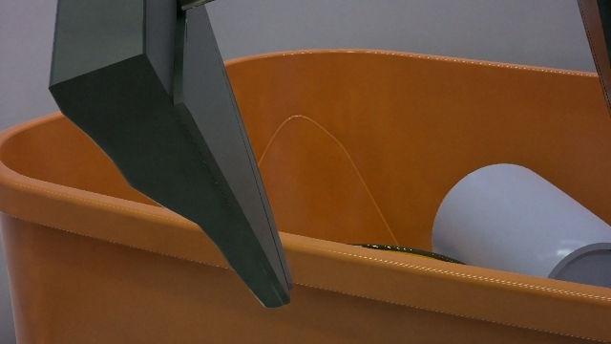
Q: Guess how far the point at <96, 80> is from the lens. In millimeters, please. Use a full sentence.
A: The point at <96, 80> lies at roughly 324 mm from the camera.
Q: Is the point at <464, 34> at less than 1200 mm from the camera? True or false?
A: True.
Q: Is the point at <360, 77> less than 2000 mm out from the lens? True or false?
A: True.
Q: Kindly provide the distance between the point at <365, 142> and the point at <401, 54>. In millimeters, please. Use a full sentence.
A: A straight line from the point at <365, 142> to the point at <401, 54> would be 52 mm long.
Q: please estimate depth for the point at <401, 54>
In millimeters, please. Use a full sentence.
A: Looking through the camera, the point at <401, 54> is about 814 mm away.
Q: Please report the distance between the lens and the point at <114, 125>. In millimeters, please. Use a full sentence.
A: The point at <114, 125> has a depth from the camera of 331 mm.
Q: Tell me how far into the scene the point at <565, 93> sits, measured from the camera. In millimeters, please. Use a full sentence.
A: The depth of the point at <565, 93> is 767 mm.
